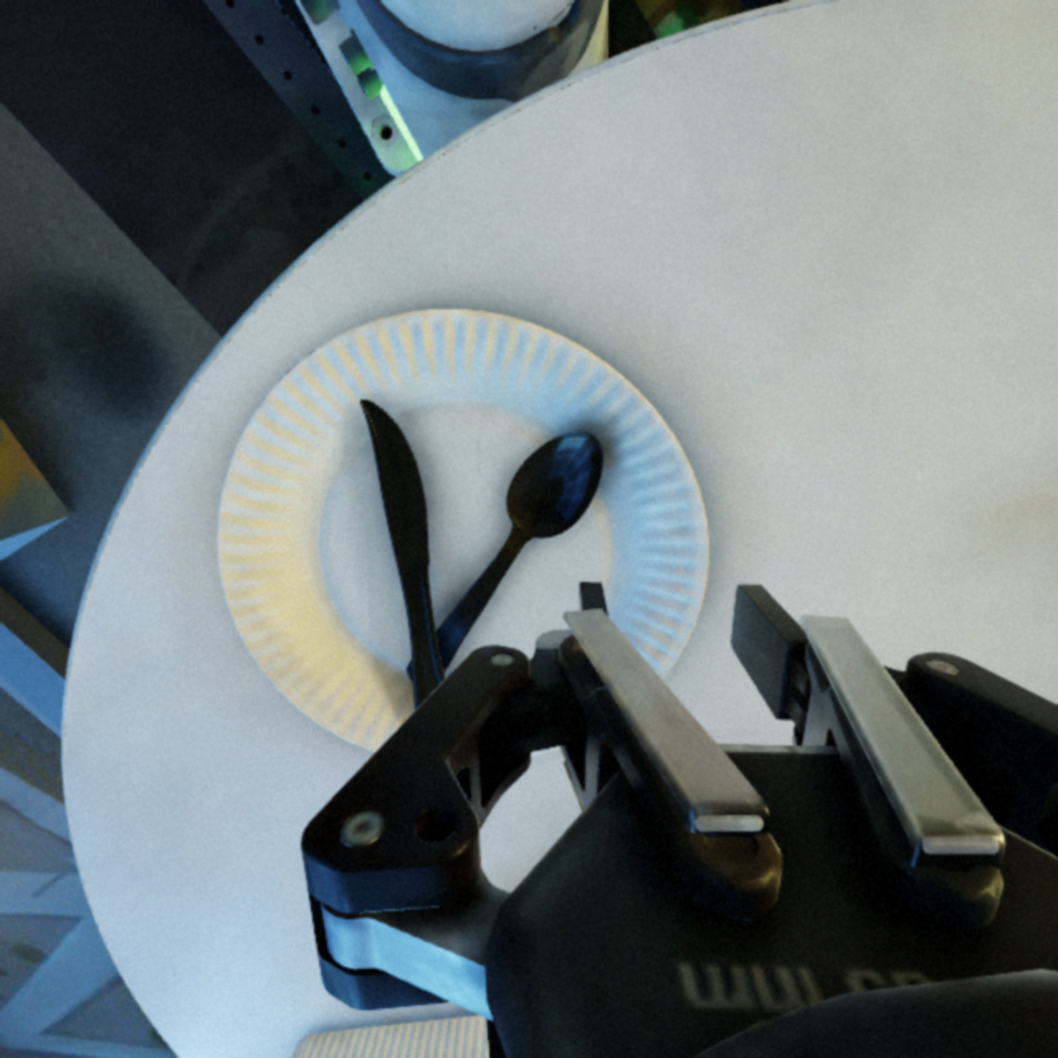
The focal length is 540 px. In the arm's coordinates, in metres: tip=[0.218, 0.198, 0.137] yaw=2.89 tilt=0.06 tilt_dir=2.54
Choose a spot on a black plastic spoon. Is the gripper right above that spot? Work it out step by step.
Black plastic spoon: at (571, 457)
Going straight down, the gripper lands at: (615, 520)
Error right in the image ≈ -0.022 m
Error up in the image ≈ 0.032 m
Image right, in the arm's axes = (cos(yaw), sin(yaw)) = (cos(2.89), sin(2.89)) = (-0.969, 0.249)
Image up, in the arm's axes = (-sin(yaw), cos(yaw)) = (-0.249, -0.969)
Move = error right * image right + error up * image up = -0.022 * (-0.969, 0.249) + 0.032 * (-0.249, -0.969) = (0.013, -0.036) m
Target = tip + move = (0.218, 0.198) + (0.013, -0.036) = (0.231, 0.162) m
Length of the move = sqrt(0.013^2 + (-0.036)^2) = 0.038 m
Lined up (within 0.02 m)? 0.038 >= 0.02, so no
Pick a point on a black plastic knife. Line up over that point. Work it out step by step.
Black plastic knife: at (405, 513)
Going straight down, the gripper lands at: (615, 520)
Error right in the image ≈ -0.097 m
Error up in the image ≈ 0.008 m
Image right, in the arm's axes = (cos(yaw), sin(yaw)) = (cos(2.89), sin(2.89)) = (-0.969, 0.249)
Image up, in the arm's axes = (-sin(yaw), cos(yaw)) = (-0.249, -0.969)
Move = error right * image right + error up * image up = -0.097 * (-0.969, 0.249) + 0.008 * (-0.249, -0.969) = (0.092, -0.032) m
Target = tip + move = (0.218, 0.198) + (0.092, -0.032) = (0.310, 0.166) m
Length of the move = sqrt(0.092^2 + (-0.032)^2) = 0.097 m
Lined up to begin with (within 0.02 m)? 0.097 >= 0.02, so no
